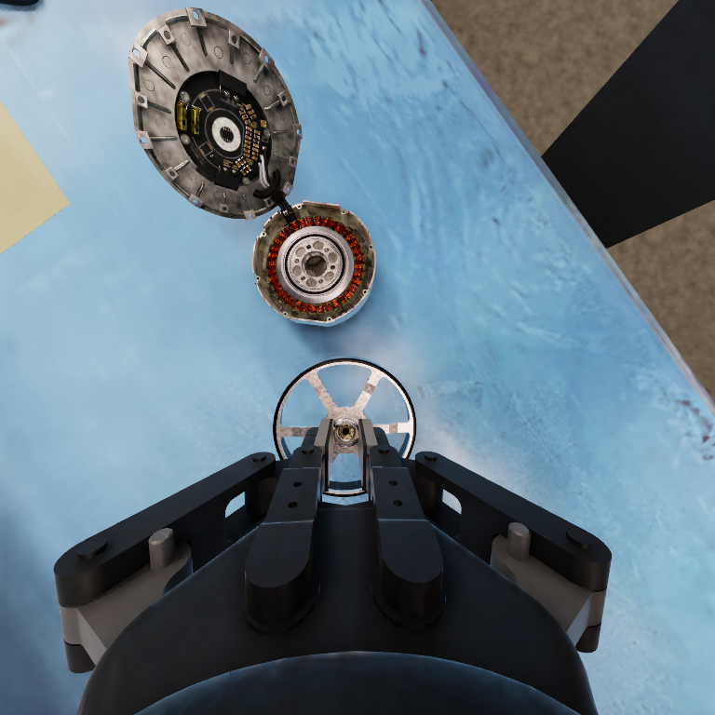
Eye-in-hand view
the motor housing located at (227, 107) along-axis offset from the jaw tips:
4.0 cm
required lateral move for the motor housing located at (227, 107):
Left
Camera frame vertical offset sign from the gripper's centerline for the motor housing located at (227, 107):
Up
